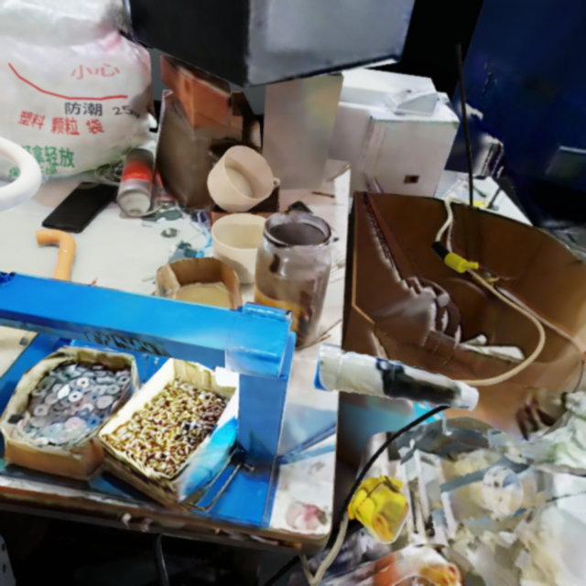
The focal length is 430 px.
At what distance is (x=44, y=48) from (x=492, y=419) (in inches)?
42.69

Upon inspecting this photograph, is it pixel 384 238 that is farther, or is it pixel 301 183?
pixel 384 238

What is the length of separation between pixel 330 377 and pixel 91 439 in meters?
0.256

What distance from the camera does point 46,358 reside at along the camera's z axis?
1.657ft

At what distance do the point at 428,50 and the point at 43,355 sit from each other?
155.6 centimetres

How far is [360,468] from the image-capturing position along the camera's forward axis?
3.045 ft

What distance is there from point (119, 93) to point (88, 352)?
1.707 ft

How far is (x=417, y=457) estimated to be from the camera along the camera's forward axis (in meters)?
0.804

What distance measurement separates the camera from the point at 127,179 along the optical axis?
0.837 metres

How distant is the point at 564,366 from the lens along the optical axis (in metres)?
1.042

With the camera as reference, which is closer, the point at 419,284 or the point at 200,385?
the point at 200,385

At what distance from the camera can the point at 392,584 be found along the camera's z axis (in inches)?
22.40

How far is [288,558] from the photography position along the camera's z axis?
56.4cm

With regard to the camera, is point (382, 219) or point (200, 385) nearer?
point (200, 385)

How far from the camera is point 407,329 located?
154.3cm

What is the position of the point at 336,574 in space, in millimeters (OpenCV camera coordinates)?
(66, 426, 651)

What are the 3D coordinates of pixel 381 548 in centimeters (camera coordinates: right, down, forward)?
(15.0, 43.3, 72.9)
